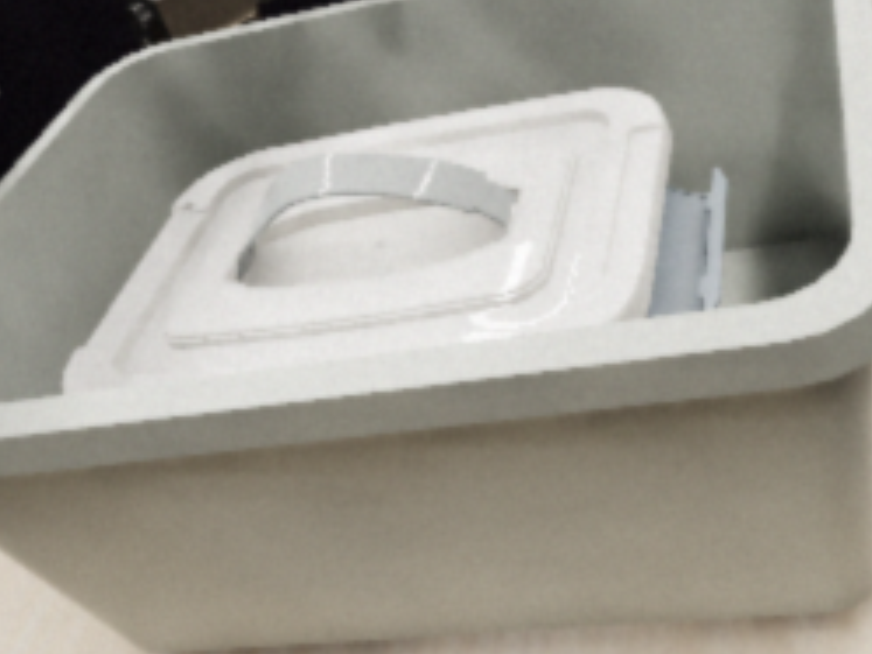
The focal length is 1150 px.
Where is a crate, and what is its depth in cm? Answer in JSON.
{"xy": [411, 529], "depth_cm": 41.4}
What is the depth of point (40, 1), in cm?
194.0
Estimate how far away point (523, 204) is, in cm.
46.0
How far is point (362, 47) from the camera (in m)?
0.583
